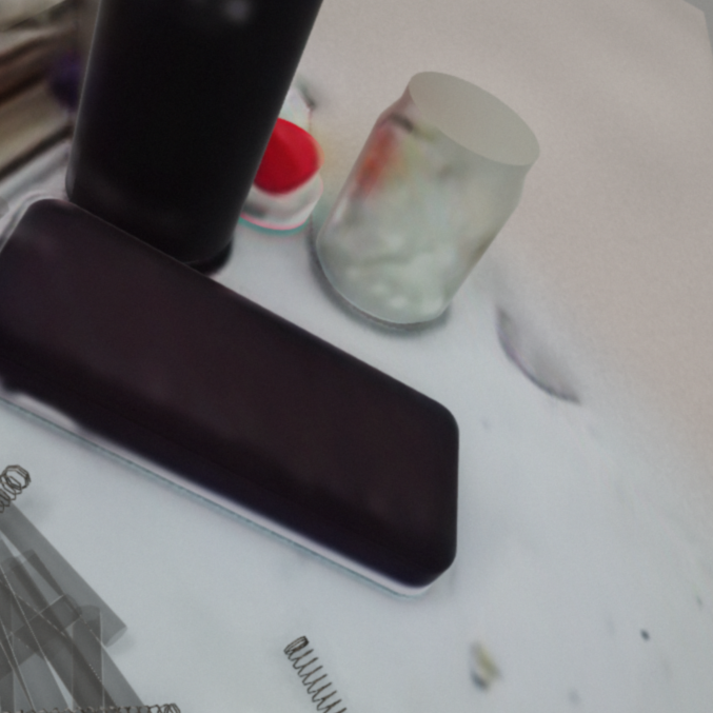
What's the distance from my viewpoint to the dark rounded slab seen at (87, 345)? Use a full sentence.

The dark rounded slab seen at (87, 345) has a depth from the camera of 9.6 inches.

How far into the scene is the jar seen at (396, 223), counting from the camera? Use a full sentence.

The jar seen at (396, 223) is at a depth of 12.4 inches.

Measure the dark rounded slab seen at (87, 345) to the jar seen at (396, 223), straight line. Use a full sentence.

The vector from the dark rounded slab seen at (87, 345) to the jar seen at (396, 223) has a length of 4.9 inches.

which is deeper the point at (259, 60) or the point at (443, 244)
Use a full sentence.

Ranking the point at (259, 60) and the point at (443, 244) by depth, the farther comes out as the point at (443, 244).

Which object lies further away from the lens, the point at (57, 210) or the point at (434, 275)? Use a full sentence.

Of the two, the point at (57, 210) and the point at (434, 275), the farther is the point at (434, 275).

camera to the point at (312, 147) distance pls
Use a full sentence.

The camera sees the point at (312, 147) at a depth of 14.1 inches.

